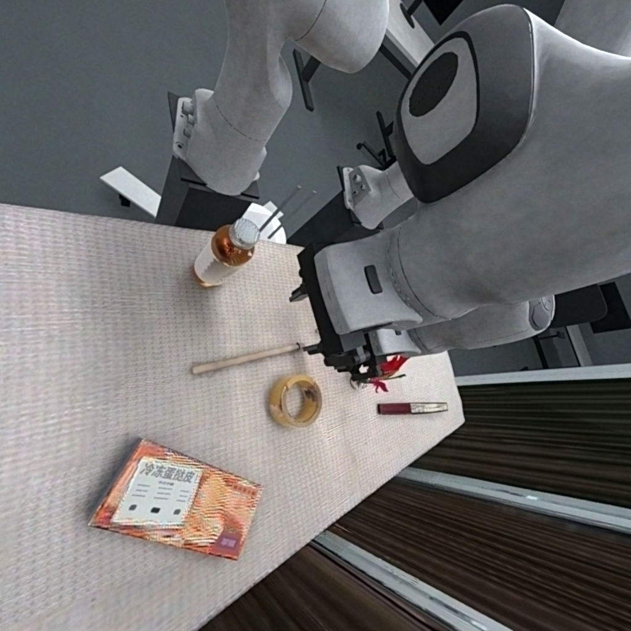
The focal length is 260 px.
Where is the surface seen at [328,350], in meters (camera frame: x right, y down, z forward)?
(0.011, 0.029, 0.211)

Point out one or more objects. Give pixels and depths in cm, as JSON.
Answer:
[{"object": "yellow tape roll", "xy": [305, 418], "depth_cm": 50.7}, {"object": "wooden drumstick", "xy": [225, 362], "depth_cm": 45.9}, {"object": "dark red folded fan", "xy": [427, 408], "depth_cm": 79.4}, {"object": "amber bottle", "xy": [213, 270], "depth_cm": 42.3}]

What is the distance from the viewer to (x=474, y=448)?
886 mm

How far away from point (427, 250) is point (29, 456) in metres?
0.479

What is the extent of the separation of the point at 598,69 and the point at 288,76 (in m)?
0.440

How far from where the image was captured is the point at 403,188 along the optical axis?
0.741 m

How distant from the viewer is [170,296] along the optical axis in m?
0.444

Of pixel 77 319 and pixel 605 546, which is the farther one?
pixel 605 546

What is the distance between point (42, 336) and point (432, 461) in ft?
3.600

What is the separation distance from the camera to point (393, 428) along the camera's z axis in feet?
2.303

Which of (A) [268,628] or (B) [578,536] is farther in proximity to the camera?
(B) [578,536]

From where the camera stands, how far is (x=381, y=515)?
30.20 inches

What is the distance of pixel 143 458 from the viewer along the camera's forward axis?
331mm

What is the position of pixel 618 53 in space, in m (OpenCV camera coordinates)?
(0.212, -0.183, 0.181)

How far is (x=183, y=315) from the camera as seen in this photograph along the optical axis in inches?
17.64

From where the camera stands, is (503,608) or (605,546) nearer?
(503,608)

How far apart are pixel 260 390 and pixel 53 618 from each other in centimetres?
34.0

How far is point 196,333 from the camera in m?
0.454
